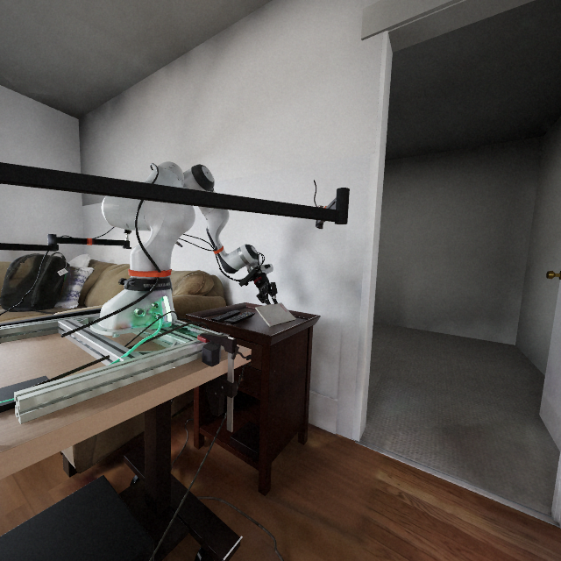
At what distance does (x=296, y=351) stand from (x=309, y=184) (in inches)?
35.20

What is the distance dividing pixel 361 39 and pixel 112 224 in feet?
4.574

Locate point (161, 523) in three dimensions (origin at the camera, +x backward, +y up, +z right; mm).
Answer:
(-800, -787, -384)

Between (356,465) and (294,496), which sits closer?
(294,496)

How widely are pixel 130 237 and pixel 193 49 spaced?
5.302 feet

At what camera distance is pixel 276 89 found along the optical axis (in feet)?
4.735

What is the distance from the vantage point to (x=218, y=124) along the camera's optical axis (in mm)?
1698

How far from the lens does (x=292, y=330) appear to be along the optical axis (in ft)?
3.397

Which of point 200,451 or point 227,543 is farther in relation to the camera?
point 200,451

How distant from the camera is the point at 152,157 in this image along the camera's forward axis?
2.118 metres

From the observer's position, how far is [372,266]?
125.6 cm

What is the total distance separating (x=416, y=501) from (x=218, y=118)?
7.682ft

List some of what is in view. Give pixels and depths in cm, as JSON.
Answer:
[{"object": "white book", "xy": [269, 314], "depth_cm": 117.9}]

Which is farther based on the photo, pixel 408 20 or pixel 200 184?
pixel 408 20

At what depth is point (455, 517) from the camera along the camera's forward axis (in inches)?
37.50

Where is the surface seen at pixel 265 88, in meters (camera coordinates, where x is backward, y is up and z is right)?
(-1.484, 1.150, -0.092)

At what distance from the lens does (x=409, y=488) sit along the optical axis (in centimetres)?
106.7

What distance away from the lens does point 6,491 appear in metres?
0.989
